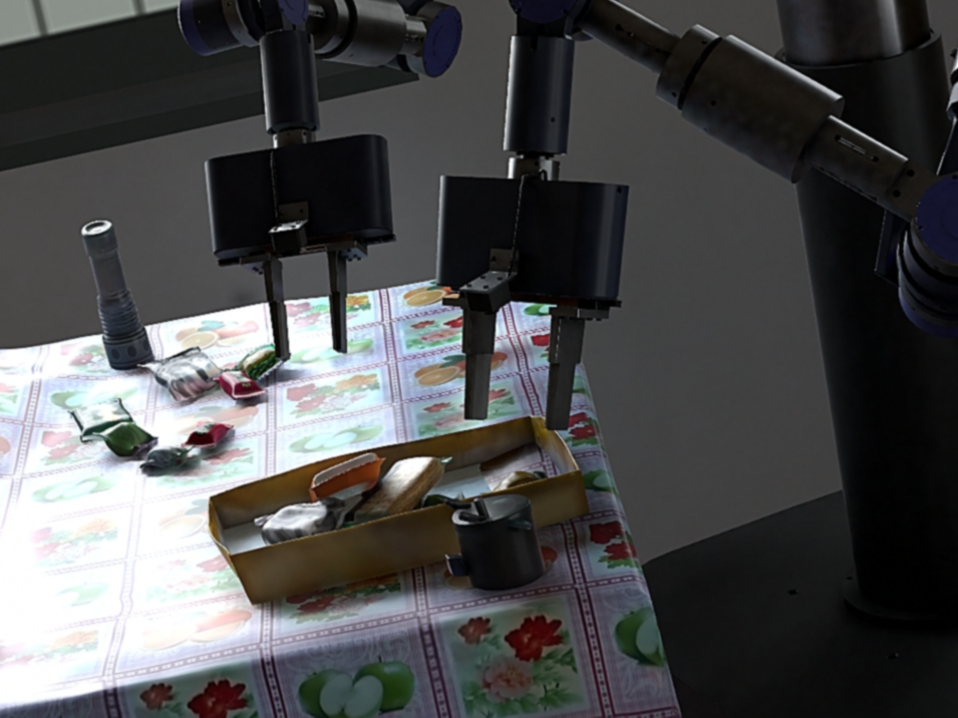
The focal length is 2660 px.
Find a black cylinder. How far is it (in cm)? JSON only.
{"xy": [492, 565], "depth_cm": 207.2}
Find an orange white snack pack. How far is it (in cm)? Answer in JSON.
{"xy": [362, 466], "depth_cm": 222.1}
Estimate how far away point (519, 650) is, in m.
2.041
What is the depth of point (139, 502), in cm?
243.5
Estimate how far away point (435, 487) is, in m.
2.319
